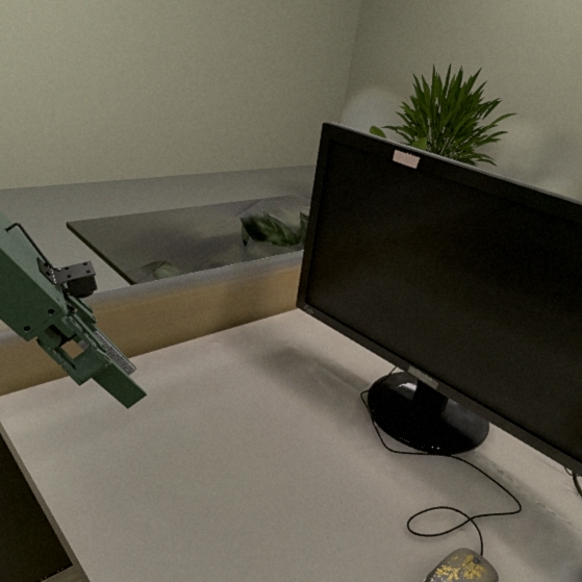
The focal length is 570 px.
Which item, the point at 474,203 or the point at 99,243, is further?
the point at 99,243

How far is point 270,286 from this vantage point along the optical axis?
3.913ft

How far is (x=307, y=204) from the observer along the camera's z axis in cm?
223.8

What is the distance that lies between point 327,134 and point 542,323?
428mm

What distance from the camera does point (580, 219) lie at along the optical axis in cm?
66.1

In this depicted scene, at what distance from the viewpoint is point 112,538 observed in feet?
2.19

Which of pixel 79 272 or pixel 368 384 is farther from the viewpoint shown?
pixel 368 384

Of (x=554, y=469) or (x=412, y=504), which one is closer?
(x=412, y=504)

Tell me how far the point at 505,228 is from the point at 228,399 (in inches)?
19.52

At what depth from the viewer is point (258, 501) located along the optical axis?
29.27 inches

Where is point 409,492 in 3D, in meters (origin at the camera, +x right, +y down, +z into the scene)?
(0.166, 0.282, 0.791)

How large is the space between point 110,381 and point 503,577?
0.52 meters

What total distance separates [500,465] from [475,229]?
0.37 m

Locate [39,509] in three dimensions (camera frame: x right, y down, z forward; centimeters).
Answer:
(-47.0, 40.8, 107.4)

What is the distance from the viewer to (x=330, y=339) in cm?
112.9

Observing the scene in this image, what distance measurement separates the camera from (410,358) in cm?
89.9

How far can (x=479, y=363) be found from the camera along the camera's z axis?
813 mm
